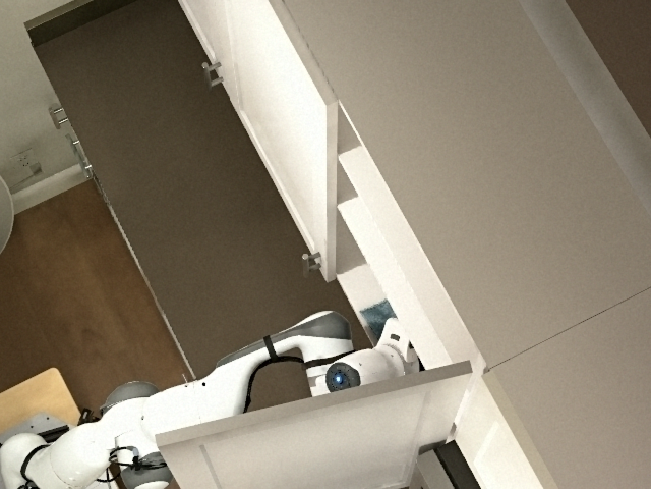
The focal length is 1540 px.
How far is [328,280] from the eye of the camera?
3.129 m

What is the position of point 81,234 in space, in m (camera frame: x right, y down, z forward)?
(-0.731, -0.029, 4.606)

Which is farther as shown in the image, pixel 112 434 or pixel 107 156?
pixel 107 156

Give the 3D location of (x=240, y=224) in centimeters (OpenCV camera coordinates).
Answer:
(-20.2, -4.7, 364.9)

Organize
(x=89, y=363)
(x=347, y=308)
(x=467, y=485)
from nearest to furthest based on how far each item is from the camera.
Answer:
(x=467, y=485), (x=347, y=308), (x=89, y=363)

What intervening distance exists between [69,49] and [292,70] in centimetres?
148.2

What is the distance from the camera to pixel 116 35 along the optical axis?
3804mm

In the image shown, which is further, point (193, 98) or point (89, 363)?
point (89, 363)

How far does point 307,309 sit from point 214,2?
95.5 cm

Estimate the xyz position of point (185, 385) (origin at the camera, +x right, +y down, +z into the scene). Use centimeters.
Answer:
(-26.2, 26.4, 288.1)

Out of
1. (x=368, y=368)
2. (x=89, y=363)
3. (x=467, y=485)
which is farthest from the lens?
(x=89, y=363)

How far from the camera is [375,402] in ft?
7.142

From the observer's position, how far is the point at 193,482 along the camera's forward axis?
95.35 inches

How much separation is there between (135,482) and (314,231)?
58.5 cm

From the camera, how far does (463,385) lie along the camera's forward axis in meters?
2.209

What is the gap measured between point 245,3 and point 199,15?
62.5 cm

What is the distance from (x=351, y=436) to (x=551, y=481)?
0.415m

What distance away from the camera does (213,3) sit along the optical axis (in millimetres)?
2878

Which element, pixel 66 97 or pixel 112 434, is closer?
pixel 112 434

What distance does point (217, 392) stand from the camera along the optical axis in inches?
112.06

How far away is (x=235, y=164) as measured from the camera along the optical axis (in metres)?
3.697

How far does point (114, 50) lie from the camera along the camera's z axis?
3.791 metres

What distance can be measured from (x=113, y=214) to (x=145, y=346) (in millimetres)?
401
